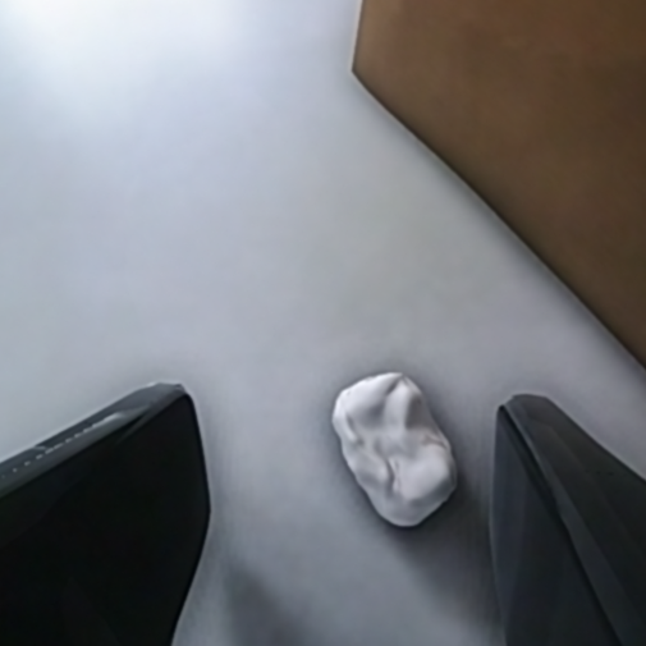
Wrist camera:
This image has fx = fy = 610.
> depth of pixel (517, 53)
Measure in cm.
Approx. 8.0 centimeters.
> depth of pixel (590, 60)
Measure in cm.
Approx. 6.8 centimeters.
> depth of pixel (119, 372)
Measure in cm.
Approx. 10.1 centimeters.
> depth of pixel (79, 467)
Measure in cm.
Approx. 5.0 centimeters.
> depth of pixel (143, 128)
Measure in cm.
Approx. 12.7 centimeters.
